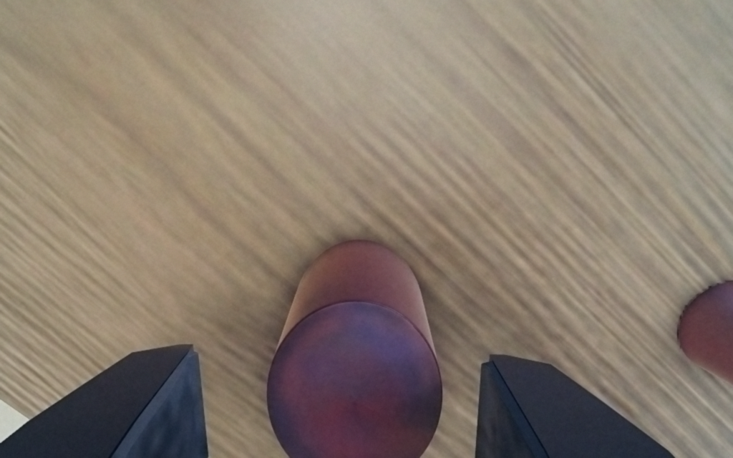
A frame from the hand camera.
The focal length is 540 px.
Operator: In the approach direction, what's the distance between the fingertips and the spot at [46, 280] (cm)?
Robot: 4.1 centimeters
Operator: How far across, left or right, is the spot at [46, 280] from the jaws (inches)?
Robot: Left: 3.1 inches
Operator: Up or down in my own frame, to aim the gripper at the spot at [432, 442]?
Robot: Down
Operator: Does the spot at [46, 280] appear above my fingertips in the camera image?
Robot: Yes
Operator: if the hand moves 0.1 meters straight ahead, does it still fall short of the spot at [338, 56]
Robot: No
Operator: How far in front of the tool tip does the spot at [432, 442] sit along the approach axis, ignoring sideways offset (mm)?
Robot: 39 millimeters
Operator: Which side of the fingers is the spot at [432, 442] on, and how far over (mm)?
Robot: Right: 23 millimeters
